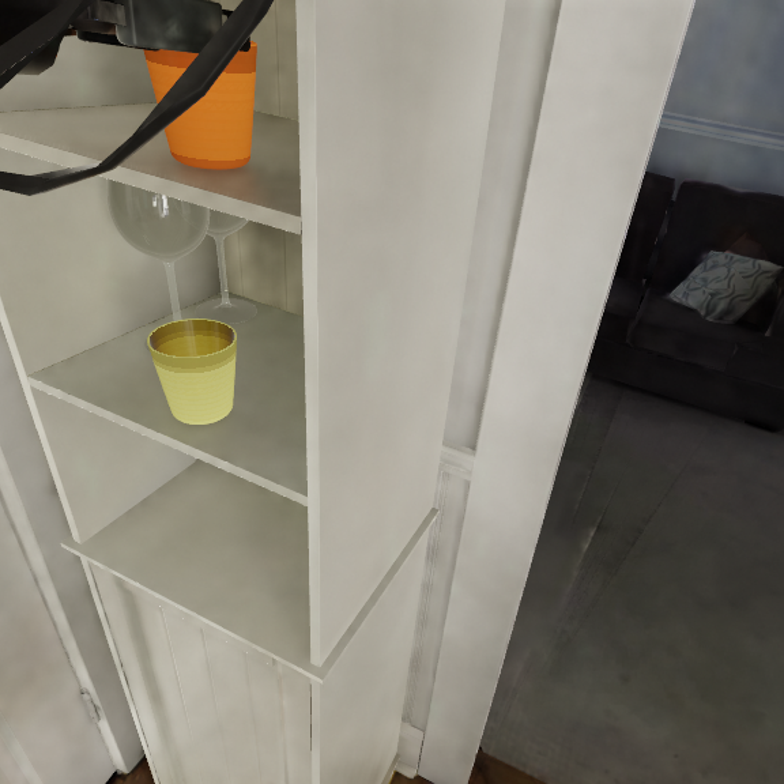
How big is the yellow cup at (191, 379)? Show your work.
Real size ≈ 10.5 cm
Edges: (191, 318), (191, 424)
Size in pixels = 424 − 318 = 106 px
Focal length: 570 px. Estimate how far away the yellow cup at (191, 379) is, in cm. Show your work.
Depth = focal length × real size ÷ size in pixels = 570 × 10.5 ÷ 106 = 56.5 cm
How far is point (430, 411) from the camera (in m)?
0.704
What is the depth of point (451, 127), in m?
0.500
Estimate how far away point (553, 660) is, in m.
1.606
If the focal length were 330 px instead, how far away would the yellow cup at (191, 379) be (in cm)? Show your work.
Depth = focal length × real size ÷ size in pixels = 330 × 10.5 ÷ 106 = 32.7 cm
